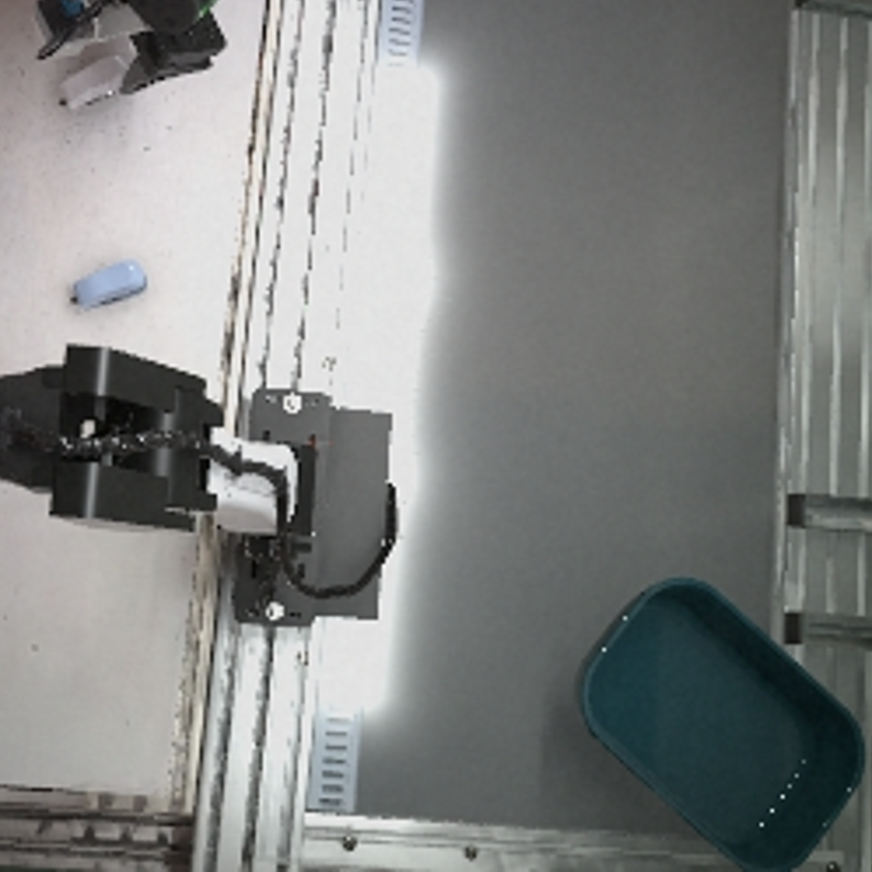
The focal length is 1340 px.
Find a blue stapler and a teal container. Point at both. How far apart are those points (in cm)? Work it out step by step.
Blue stapler: at (127, 278), depth ≈ 112.4 cm
Teal container: at (677, 691), depth ≈ 117.8 cm
Gap across the image ≈ 59.7 cm
Depth gap = 117.8 − 112.4 = 5.4 cm
Total distance = √(gap across the image² + depth gap²) = √(59.7² + 5.4²) = 59.9 cm
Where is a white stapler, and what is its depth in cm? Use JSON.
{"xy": [110, 71], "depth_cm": 115.7}
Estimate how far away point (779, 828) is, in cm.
115.8
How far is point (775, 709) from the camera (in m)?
1.191
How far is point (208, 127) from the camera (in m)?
1.200
